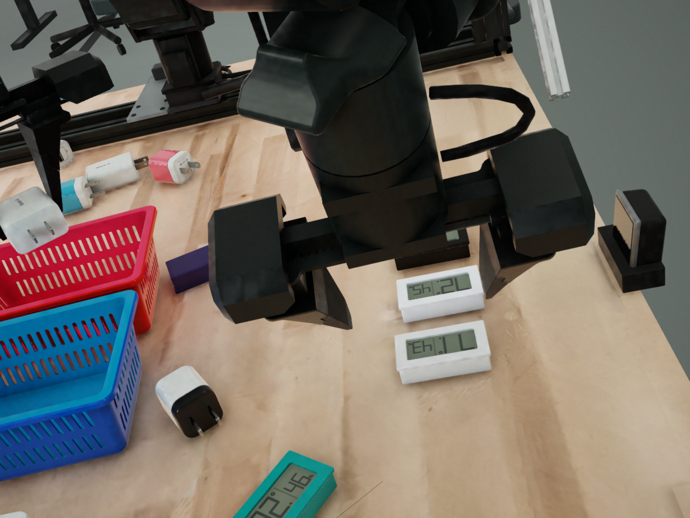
Of the blue plastic basket at pixel (51, 440) and the surface at (165, 0), the more remote from the camera is the surface at (165, 0).
Seen from the camera, the red plastic basket at pixel (121, 281) lies at a depth of 55.8cm.
Along the camera's viewing axis, the white box at pixel (469, 338) is 48.8cm out.
The white block at pixel (25, 230) has a depth from the camera of 56.1cm.
The image puts the surface at (42, 406) at a depth of 55.2cm.
The surface at (521, 131) has a depth from the camera of 34.1cm.
The surface at (509, 43) sits 89.2cm from the camera.
